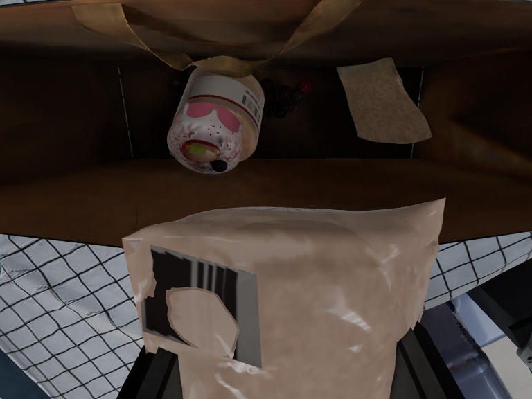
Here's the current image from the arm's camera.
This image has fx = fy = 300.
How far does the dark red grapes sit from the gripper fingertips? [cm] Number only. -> 29.1
